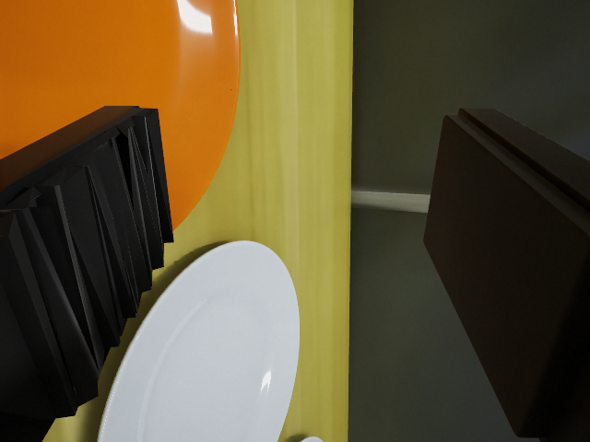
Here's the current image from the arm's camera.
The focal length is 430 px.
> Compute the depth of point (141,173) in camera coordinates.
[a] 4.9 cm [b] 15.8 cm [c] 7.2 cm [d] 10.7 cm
[c] 7.2 cm
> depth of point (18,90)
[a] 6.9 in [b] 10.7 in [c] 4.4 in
[c] 4.4 in
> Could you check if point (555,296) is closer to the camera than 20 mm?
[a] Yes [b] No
[b] No
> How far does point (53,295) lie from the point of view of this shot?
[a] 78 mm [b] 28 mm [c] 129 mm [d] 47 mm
[d] 47 mm
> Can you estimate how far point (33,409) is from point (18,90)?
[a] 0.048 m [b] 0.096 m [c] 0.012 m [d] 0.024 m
[b] 0.096 m
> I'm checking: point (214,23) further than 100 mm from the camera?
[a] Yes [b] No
[a] Yes
